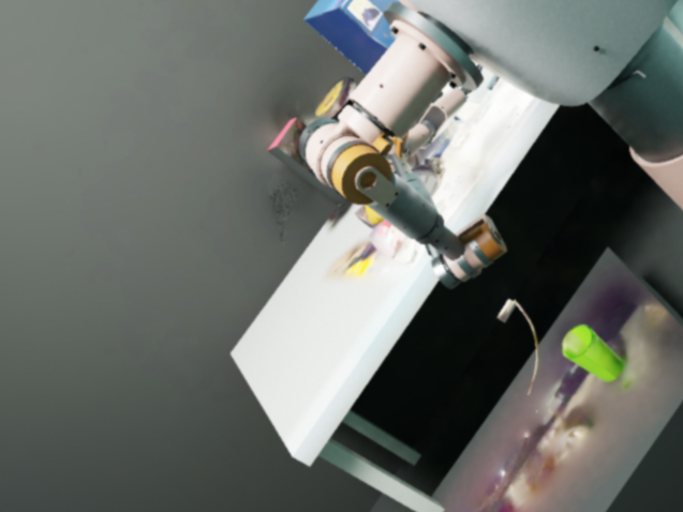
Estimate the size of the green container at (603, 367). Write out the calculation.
True size ≈ 14.8 cm
Opposite edges: (568, 332), (614, 379)
Size in the image = √((614 - 568)² + (379 - 332)²) = 66 px
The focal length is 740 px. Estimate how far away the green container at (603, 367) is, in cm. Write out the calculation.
Distance from the camera = focal length × true size / size in the image = 740 × 14.8 / 66 = 165.9 cm
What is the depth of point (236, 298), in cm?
219.5
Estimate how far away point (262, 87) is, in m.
2.147
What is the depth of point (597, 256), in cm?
241.0
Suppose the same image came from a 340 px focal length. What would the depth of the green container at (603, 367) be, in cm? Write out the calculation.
Distance from the camera = focal length × true size / size in the image = 340 × 14.8 / 66 = 76.2 cm
